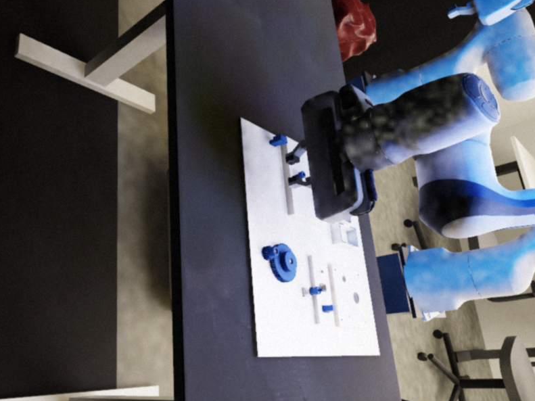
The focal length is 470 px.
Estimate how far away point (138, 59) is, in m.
1.438
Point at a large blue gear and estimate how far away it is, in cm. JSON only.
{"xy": [287, 270], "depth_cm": 74.2}
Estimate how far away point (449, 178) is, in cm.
60.6
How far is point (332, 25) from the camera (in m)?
1.247
